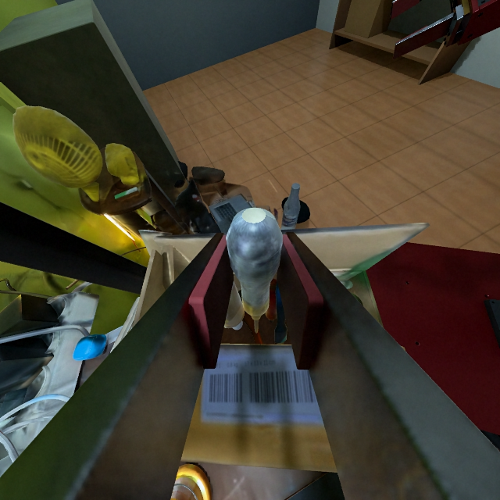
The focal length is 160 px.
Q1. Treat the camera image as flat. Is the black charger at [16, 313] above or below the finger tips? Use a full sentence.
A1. The black charger at [16, 313] appears below the finger tips in the camera image.

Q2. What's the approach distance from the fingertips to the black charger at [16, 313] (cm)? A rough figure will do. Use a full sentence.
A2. Along where the gripper points, the separation between its tips and the black charger at [16, 313] is 8cm.

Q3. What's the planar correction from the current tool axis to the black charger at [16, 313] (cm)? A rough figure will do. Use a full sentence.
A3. For a straight-on approach to the black charger at [16, 313], shift the end effector 31cm left and 13cm down.

